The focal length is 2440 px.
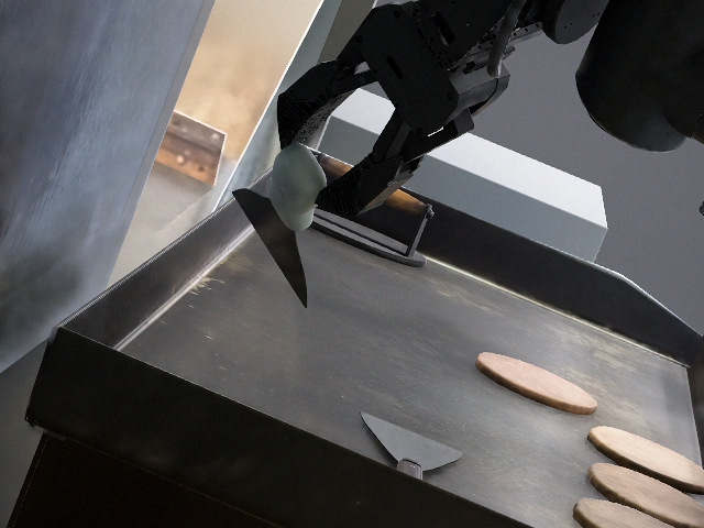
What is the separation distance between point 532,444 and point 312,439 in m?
0.537

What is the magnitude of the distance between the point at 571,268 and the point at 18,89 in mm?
943

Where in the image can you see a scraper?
[277,213]

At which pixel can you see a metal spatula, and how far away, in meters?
(432, 452), 1.826 meters

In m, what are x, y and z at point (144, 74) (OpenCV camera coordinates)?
(-0.210, -0.192, 2.468)

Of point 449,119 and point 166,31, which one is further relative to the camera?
point 166,31

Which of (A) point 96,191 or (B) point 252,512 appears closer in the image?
(B) point 252,512

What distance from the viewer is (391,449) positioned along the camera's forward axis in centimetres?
177.7

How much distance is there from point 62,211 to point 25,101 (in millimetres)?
388

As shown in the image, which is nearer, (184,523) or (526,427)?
(184,523)

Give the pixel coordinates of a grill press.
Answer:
(348, 233)

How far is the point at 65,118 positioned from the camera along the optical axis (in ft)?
6.929

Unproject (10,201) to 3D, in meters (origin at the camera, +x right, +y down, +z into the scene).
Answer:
(-0.282, -0.051, 2.013)

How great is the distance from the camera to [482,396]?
2.107 m

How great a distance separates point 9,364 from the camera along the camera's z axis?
2340 mm

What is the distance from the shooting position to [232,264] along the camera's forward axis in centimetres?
223.3

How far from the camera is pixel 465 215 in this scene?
2660 mm

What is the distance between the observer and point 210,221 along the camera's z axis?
206.2 centimetres

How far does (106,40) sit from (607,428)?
1.835 feet

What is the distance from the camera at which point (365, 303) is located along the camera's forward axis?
230.6 centimetres
